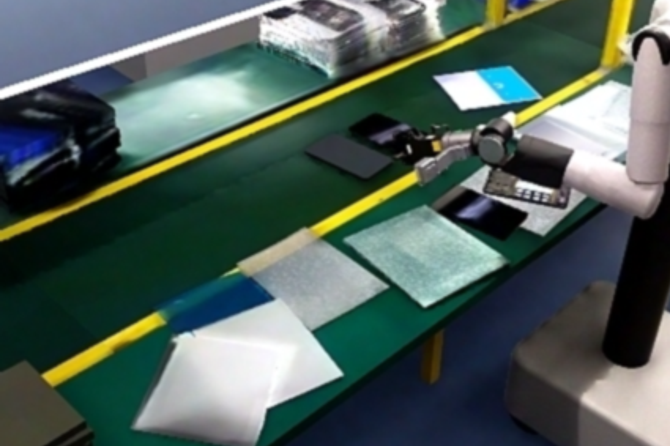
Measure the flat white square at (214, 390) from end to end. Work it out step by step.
True size ≈ 20.3 cm
Opposite edges: (153, 380), (267, 400)
Size in pixels = √((267 - 153)² + (400 - 380)²) = 116 px
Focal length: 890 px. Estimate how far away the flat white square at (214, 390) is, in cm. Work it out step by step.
Depth = focal length × true size / size in pixels = 890 × 20.3 / 116 = 155.8 cm
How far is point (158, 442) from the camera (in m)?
1.410
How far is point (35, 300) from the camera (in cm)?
167.4
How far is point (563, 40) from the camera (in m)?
2.800
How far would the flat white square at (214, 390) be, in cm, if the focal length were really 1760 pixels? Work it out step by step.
Depth = focal length × true size / size in pixels = 1760 × 20.3 / 116 = 308.0 cm
